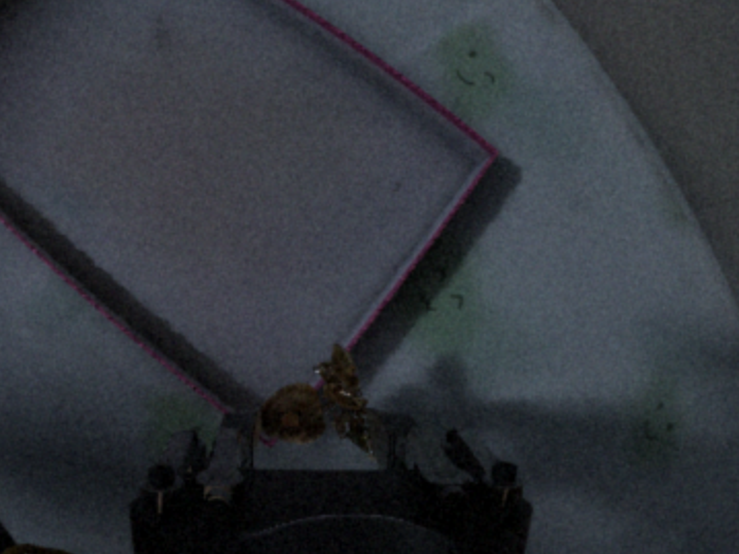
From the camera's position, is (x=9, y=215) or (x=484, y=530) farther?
(x=9, y=215)

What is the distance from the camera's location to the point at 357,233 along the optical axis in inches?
11.94

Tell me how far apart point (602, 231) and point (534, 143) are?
0.068m

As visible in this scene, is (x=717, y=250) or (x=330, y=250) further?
(x=717, y=250)

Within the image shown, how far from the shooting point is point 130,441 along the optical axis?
28.2cm

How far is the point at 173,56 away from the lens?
29.5cm

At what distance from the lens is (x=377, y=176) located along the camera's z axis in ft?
1.007

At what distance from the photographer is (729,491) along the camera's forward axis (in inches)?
13.20

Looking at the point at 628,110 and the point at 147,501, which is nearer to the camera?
the point at 147,501

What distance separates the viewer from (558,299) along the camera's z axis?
0.321 metres

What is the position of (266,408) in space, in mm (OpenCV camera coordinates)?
(-41, 54, 221)

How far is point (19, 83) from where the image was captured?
0.281m

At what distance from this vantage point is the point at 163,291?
0.286m

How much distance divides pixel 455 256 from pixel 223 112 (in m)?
0.153

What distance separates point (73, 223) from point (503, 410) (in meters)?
0.266

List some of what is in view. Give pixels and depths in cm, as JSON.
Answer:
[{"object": "amber gem pendant", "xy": [303, 408], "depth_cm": 22.0}, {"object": "pink tray", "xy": [198, 213], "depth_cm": 29.2}]

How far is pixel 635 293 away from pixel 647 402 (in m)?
0.070

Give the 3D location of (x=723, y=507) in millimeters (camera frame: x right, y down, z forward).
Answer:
(265, 163, 334)
